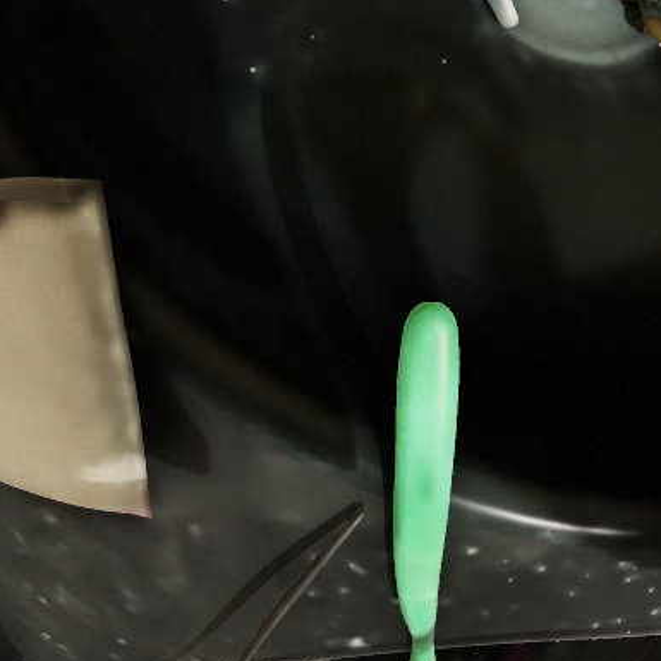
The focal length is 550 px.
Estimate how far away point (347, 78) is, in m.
0.217
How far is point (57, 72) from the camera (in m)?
0.118
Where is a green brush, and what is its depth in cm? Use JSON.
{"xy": [428, 337], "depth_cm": 11.6}
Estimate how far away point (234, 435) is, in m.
0.137
